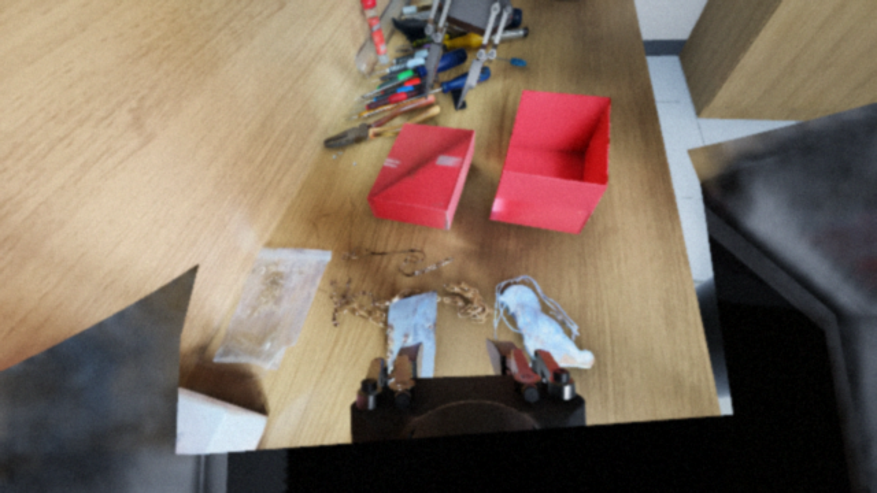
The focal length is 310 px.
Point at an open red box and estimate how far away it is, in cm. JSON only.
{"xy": [544, 136], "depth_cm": 38.2}
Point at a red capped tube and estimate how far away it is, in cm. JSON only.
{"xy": [376, 32], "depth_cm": 50.9}
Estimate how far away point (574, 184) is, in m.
0.271
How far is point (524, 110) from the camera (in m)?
0.360
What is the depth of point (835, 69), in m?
1.128
